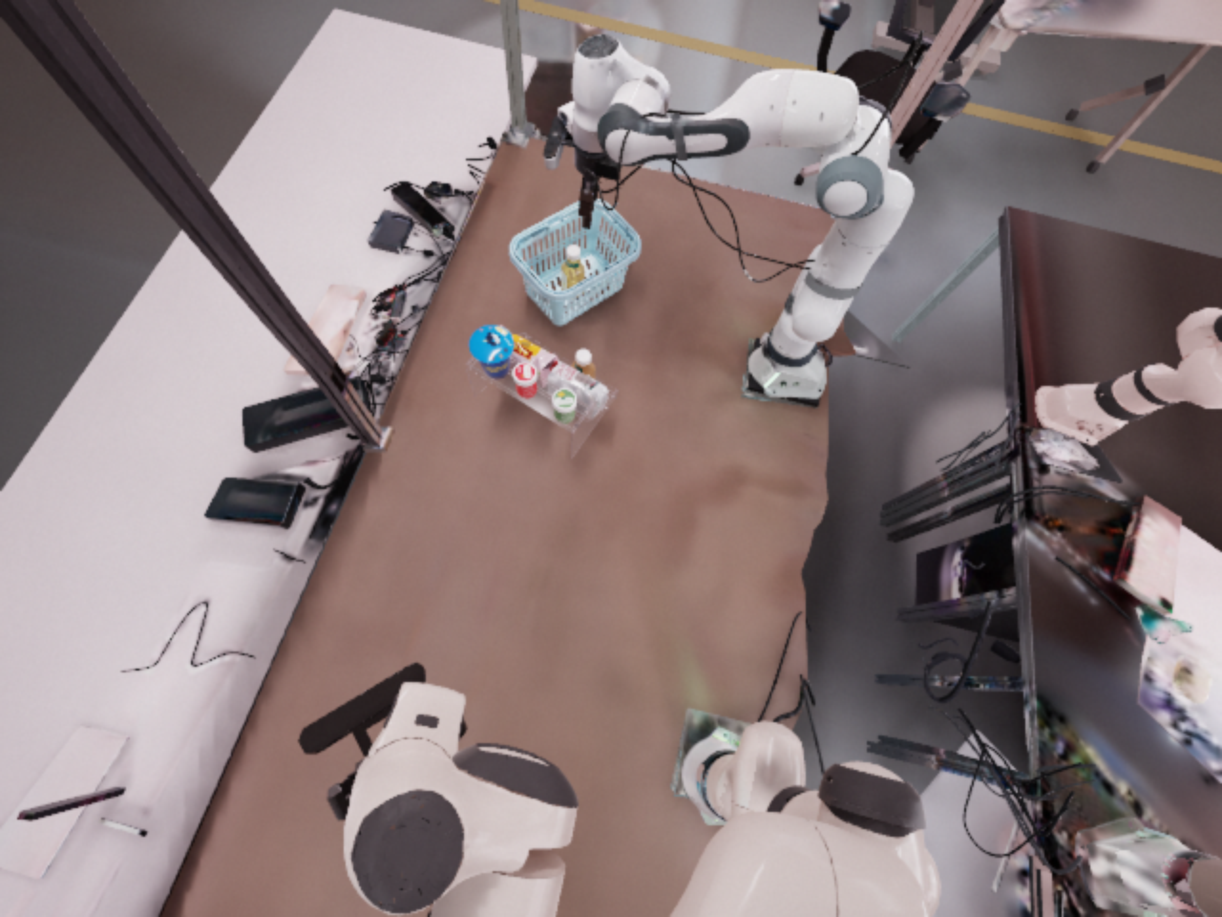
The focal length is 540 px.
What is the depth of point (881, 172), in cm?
89.5
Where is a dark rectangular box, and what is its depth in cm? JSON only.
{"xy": [384, 232], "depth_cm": 162.2}
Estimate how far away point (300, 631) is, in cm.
122.1
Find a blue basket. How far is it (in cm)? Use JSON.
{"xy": [541, 230], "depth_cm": 146.6}
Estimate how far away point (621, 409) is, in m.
1.486
